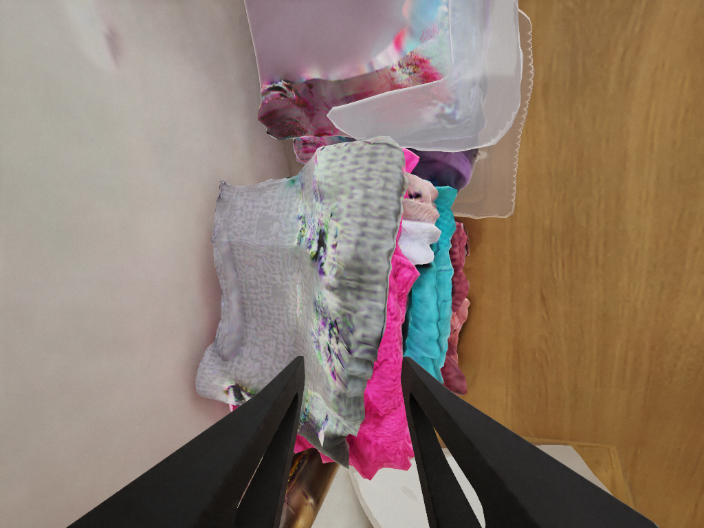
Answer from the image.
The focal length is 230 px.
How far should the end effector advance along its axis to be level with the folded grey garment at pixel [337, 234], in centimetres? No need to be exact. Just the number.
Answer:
2
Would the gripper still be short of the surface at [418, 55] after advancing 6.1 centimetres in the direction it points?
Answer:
Yes.
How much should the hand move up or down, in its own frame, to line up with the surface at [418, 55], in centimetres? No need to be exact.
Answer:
up by 16
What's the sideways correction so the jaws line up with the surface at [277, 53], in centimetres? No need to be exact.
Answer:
left by 6
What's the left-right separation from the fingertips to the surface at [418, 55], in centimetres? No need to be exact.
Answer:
right by 4
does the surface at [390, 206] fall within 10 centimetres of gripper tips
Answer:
Yes.
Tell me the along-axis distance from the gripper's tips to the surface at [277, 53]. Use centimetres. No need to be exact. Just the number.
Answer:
16
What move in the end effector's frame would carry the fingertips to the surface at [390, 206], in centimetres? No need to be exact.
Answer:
right by 2, then up by 7, then forward by 1
